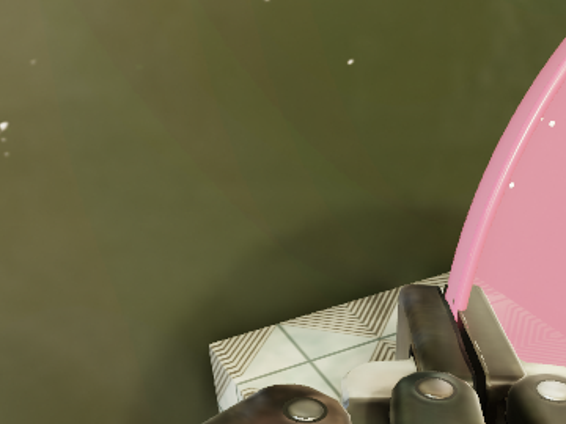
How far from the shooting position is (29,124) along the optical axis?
0.29 metres

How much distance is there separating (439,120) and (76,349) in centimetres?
16.0

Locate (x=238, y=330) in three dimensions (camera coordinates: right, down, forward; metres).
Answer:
(-0.017, 0.045, 0.345)

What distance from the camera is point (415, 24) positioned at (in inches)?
13.16

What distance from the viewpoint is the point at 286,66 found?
0.32 m

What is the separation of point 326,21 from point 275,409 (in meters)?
0.22

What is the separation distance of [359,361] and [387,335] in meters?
0.02

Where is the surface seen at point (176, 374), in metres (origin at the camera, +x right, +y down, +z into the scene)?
(-0.039, 0.060, 0.341)

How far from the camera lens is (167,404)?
13.50 inches

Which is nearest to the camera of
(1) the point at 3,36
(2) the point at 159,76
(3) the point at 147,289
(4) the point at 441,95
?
(1) the point at 3,36

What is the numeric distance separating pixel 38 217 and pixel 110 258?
2.9 centimetres

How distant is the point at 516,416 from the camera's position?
0.394ft

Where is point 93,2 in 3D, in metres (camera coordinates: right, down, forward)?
(-0.060, -0.067, 0.289)

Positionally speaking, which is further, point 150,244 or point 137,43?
point 150,244

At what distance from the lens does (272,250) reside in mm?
340

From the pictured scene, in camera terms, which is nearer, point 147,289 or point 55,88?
point 55,88

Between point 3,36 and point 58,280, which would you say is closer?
point 3,36

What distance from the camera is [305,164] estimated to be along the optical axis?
0.34m

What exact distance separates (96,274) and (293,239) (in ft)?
0.24

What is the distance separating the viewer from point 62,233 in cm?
30.8

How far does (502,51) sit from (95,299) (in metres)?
0.18

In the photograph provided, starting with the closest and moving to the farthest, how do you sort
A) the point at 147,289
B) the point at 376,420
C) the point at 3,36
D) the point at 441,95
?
the point at 376,420 → the point at 3,36 → the point at 147,289 → the point at 441,95

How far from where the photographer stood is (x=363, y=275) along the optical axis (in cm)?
35.9
